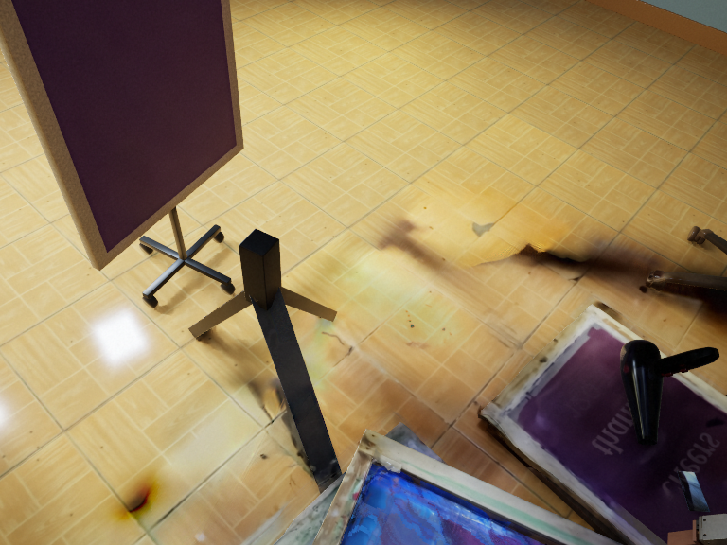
Which of the two, pixel (646, 443) or pixel (311, 184), is further from the camera?
A. pixel (646, 443)
B. pixel (311, 184)
Answer: B. pixel (311, 184)
Which of the two, the card located at (694, 496) or pixel (460, 144), is further from the camera?
A. the card located at (694, 496)
B. pixel (460, 144)
Answer: B. pixel (460, 144)
Which of the two, pixel (353, 466) or pixel (339, 114), is further from the camera?
A. pixel (353, 466)
B. pixel (339, 114)
Answer: B. pixel (339, 114)
Which of the two, pixel (274, 513) or pixel (362, 392), is further from the camera?
A. pixel (274, 513)
B. pixel (362, 392)
Answer: B. pixel (362, 392)
camera to the black hair dryer located at (642, 392) distance pls
A. 2.0ft
B. 9.2ft
C. 1.0ft
D. 4.3ft
Answer: D. 4.3ft
need distance the black hair dryer located at (642, 392) to the card located at (694, 496)
A. 0.8ft
B. 1.6ft
Answer: A. 0.8ft
